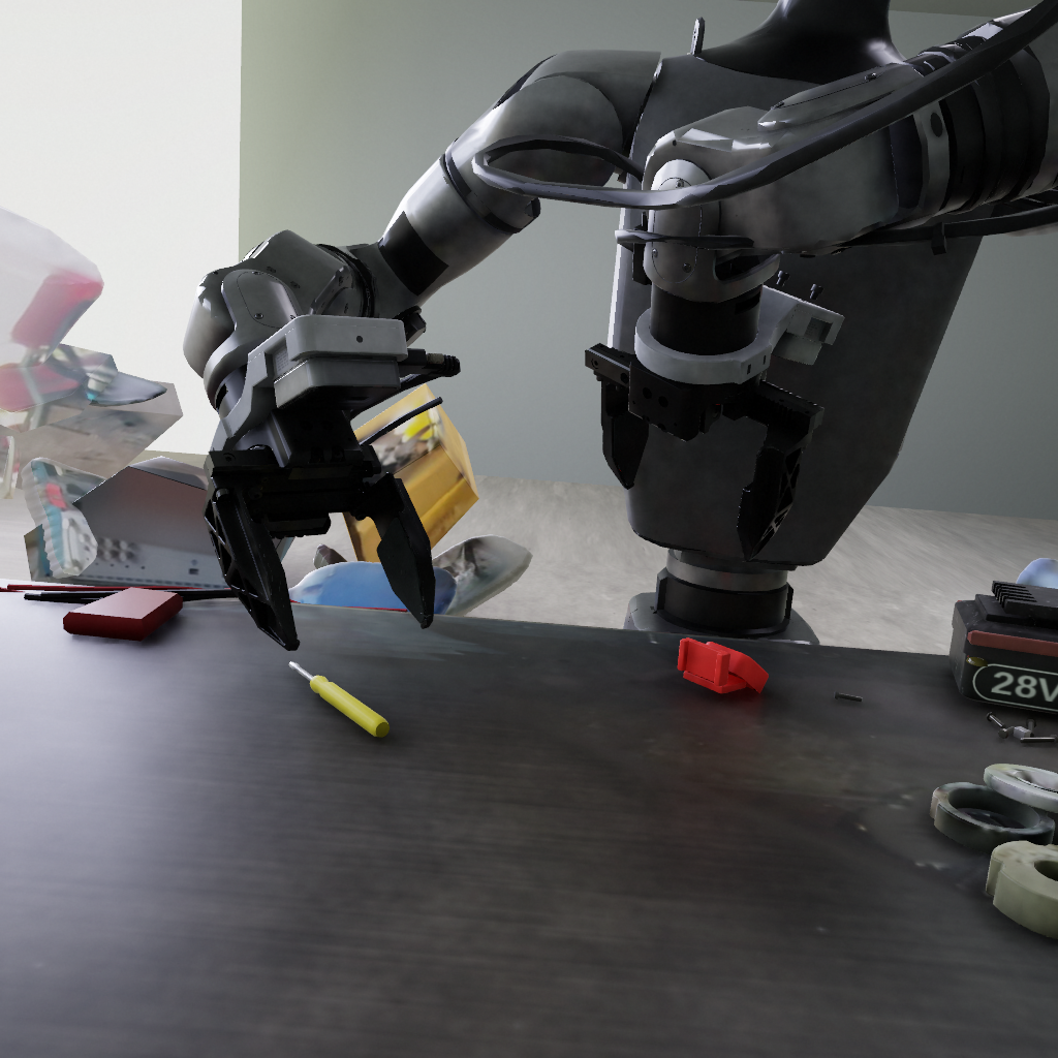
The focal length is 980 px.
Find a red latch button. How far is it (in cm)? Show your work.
Position in the image: (706, 670)
Endpoints: (678, 653), (764, 685)
Size in pixels = √((764 - 678)² + (685 - 653)²) = 92 px
Real size ≈ 4.7 cm
Distance = focal length · real size / size in pixels = 980 · 4.7 / 92 = 50.1 cm
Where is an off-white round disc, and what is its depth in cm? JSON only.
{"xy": [1044, 781], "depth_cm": 39.0}
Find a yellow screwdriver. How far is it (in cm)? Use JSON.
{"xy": [342, 705], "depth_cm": 42.9}
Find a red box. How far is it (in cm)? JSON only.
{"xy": [107, 618], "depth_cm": 50.5}
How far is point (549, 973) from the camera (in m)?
0.269
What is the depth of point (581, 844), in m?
0.338
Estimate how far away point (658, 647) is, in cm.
56.2
